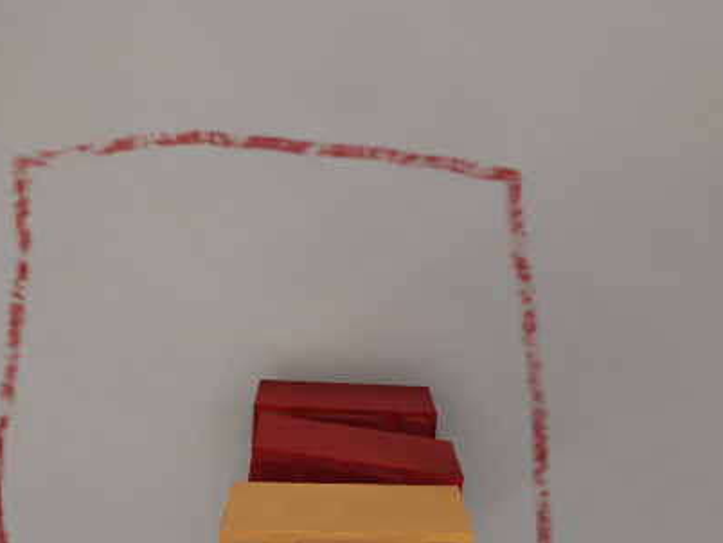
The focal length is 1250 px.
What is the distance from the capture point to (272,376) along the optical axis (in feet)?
0.78

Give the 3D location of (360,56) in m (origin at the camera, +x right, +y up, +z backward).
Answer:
(0.000, 0.040, -0.229)

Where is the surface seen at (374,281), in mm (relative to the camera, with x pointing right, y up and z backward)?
(2, -2, -235)

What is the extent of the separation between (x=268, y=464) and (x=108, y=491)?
0.215 feet

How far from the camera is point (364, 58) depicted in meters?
0.23

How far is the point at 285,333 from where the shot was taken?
9.31 inches

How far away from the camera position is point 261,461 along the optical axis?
7.34 inches

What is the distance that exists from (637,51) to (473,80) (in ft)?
0.10

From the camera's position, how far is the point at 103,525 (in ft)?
0.79

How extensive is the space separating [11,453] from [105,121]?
0.217 ft

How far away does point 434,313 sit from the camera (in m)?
0.24

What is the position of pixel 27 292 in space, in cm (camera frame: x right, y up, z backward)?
(-6.3, -0.4, -23.4)

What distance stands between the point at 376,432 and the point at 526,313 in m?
0.05

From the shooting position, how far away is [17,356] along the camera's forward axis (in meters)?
0.24

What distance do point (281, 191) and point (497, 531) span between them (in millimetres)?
77

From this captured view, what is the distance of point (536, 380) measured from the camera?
0.784ft

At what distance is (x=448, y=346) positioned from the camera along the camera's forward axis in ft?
0.78
